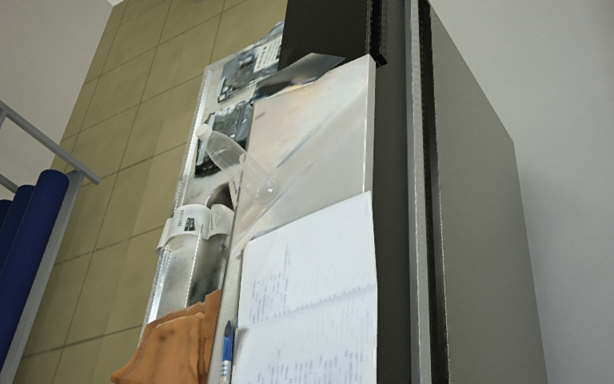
camera range to the surface at (x=285, y=176) (m) ... 1.49
the surface at (x=285, y=206) observed depth (m) ... 1.43
the clear plastic bottle at (x=221, y=147)/the surface at (x=223, y=258) farther from lens ... surface at (x=223, y=258)
range to the open white notebook at (x=335, y=290) (m) ... 1.21
